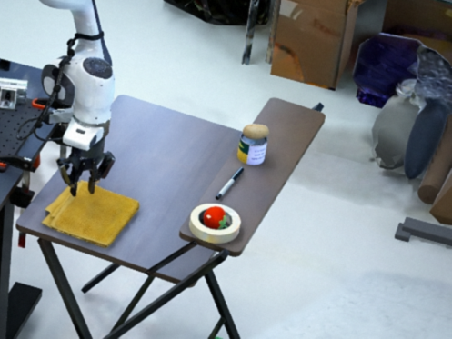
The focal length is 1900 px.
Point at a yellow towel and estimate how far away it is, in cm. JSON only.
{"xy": [106, 220], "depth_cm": 439.4}
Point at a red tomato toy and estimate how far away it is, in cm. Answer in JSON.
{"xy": [215, 217], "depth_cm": 419.8}
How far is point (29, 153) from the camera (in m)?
4.51
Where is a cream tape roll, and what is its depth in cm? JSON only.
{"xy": [224, 238], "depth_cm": 418.6}
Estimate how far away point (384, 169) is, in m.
5.93
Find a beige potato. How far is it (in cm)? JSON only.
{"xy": [250, 131], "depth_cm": 441.9}
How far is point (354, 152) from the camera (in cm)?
598.8
